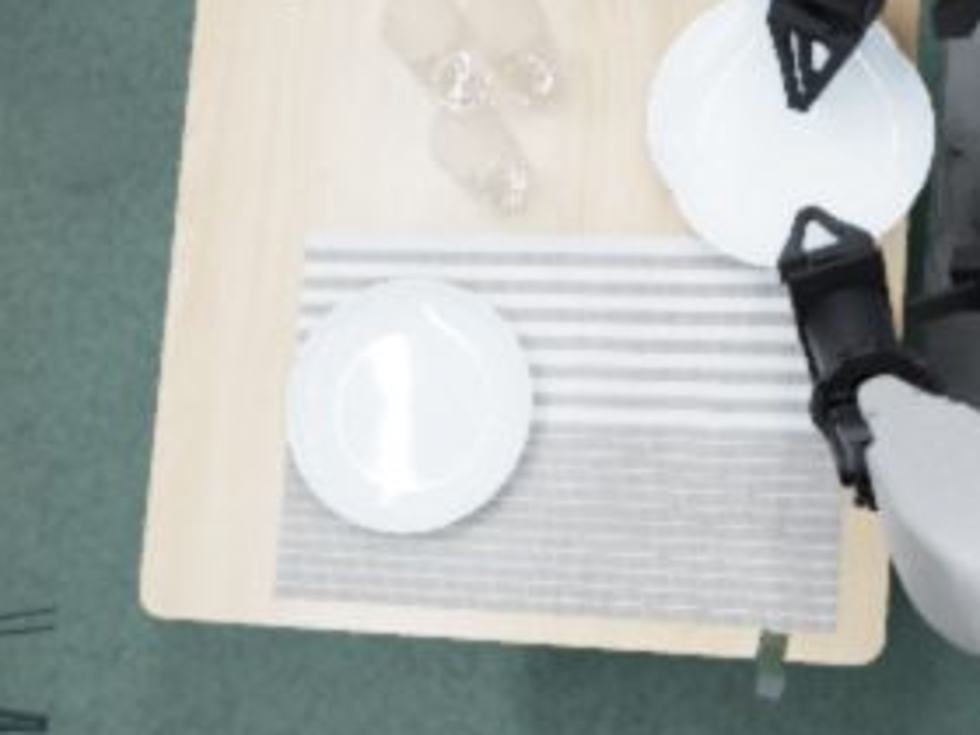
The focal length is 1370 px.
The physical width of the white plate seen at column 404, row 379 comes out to 0.199 meters.
